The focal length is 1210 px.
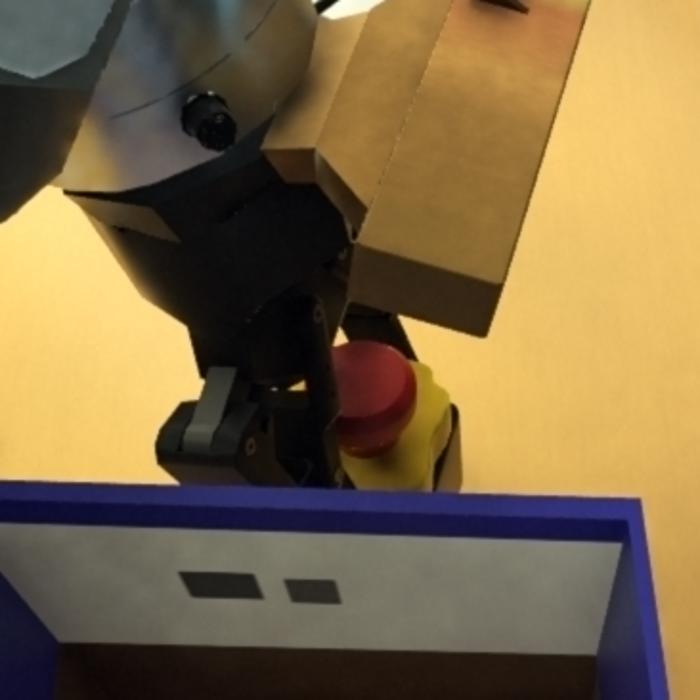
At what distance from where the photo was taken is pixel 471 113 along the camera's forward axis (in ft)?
0.945

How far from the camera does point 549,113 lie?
0.291 metres

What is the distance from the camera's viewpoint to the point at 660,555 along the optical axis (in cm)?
49.9

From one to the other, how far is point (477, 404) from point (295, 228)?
0.793 feet

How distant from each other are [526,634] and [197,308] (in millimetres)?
126

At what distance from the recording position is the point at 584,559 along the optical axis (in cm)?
27.9

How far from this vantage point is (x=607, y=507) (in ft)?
0.863

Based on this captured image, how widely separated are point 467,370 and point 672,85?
8.45 inches

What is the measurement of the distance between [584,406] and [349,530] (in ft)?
0.946

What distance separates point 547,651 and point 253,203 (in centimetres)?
14.5

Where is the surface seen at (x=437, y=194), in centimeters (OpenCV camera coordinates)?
(2.0, -3.5, 27.2)

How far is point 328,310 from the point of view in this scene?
38.9 cm

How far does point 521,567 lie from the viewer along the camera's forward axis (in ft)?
0.937

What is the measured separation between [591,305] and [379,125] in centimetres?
30.6

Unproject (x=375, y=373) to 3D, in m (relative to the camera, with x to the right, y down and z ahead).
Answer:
(0.009, 0.008, 0.410)

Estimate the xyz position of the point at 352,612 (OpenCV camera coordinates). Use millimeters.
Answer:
(1, 69, 316)

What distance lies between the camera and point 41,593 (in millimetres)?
321

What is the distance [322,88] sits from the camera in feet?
0.996
